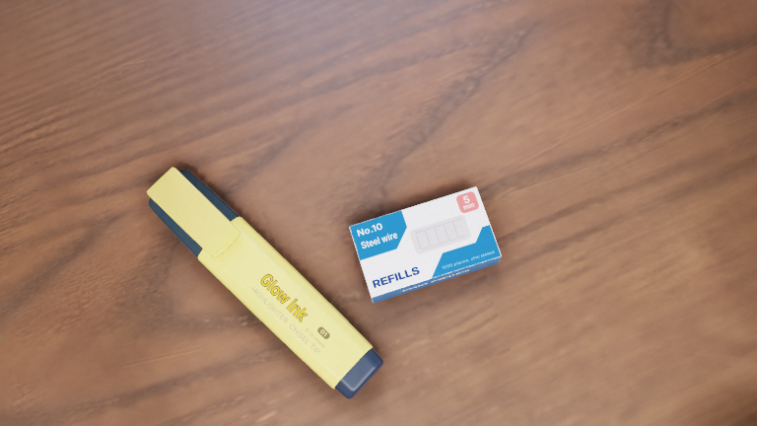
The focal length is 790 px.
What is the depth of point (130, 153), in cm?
33.9
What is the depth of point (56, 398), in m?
0.313
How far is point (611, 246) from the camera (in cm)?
31.9
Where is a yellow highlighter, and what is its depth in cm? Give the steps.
Position in the image: (334, 364)
Edges: (229, 247), (367, 381)
Apparent span = √((367 − 229)² + (381 − 247)²) = 192 px
True span ≈ 7.5 cm
Depth = focal length × true span / apparent span = 790 × 7.5 / 192 = 30.9 cm
